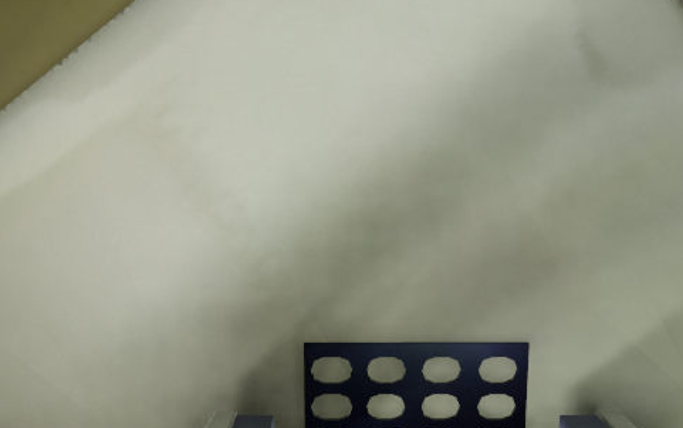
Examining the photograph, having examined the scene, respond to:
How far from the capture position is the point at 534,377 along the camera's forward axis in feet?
0.472

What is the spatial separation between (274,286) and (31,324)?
0.168 feet

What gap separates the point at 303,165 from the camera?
0.138 metres

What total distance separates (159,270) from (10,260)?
0.100ft

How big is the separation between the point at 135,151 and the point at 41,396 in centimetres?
5.6

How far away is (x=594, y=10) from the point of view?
0.134 meters

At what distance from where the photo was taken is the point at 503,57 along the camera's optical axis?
135mm

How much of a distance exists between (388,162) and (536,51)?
0.036 meters

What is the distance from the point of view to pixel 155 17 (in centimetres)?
13.4

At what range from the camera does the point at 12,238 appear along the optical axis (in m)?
0.140

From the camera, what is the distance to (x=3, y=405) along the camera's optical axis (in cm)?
14.5

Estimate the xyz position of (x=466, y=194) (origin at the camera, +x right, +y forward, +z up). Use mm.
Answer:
(25, 139, 4)

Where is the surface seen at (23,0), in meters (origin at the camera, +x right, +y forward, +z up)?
(-0.044, 0.096, 0.029)

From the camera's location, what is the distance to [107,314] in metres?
0.142

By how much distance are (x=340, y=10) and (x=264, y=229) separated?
0.045 m

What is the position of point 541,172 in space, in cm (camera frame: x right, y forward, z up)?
(4.0, 13.8, 0.8)

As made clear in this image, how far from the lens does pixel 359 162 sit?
13.8cm
